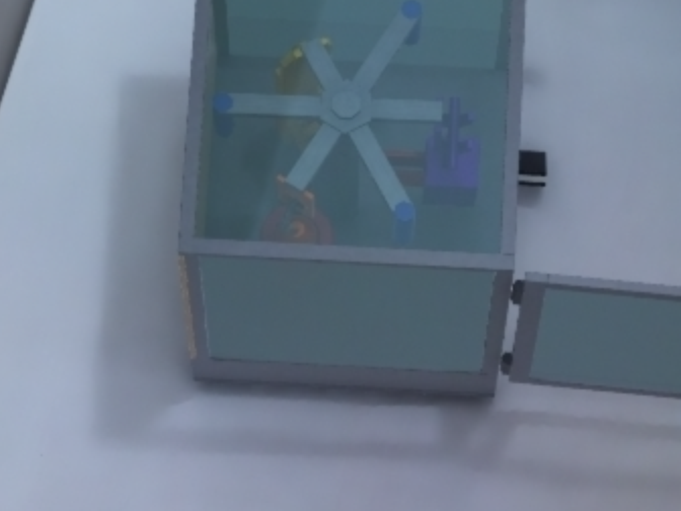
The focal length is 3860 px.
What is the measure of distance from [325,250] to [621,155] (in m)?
0.343

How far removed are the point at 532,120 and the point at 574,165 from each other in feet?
0.126

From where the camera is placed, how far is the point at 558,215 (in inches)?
92.09

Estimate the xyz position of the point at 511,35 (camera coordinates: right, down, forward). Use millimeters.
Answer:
(93, -120, 2101)

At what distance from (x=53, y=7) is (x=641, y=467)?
1.509ft

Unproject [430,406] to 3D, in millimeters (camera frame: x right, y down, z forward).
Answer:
(54, 90, 2303)

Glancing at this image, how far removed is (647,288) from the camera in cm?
206.1

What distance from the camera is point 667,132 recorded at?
235.5 cm

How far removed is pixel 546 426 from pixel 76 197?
317 millimetres

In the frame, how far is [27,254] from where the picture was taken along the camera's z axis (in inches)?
91.76

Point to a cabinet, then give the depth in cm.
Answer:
[309, 37], 210.2 cm

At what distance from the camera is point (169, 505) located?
7.494 feet

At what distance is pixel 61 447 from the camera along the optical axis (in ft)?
7.528

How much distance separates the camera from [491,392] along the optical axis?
7.524ft

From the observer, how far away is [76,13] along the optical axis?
2.378m
